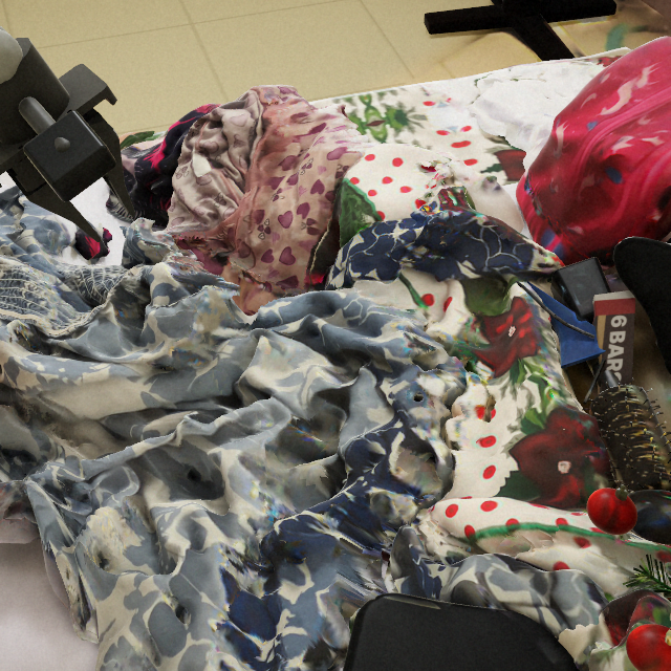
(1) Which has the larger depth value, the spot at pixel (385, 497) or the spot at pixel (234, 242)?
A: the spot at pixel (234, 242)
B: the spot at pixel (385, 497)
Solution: A
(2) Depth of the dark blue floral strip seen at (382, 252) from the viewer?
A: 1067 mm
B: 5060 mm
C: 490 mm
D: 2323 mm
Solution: A
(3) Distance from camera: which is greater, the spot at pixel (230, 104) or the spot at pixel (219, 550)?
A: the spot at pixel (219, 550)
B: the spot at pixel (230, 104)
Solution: B
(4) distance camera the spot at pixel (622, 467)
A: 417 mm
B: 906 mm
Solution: B
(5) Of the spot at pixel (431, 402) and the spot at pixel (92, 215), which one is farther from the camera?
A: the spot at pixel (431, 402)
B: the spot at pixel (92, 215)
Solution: B
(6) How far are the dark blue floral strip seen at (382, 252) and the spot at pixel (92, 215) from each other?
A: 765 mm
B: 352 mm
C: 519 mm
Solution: B
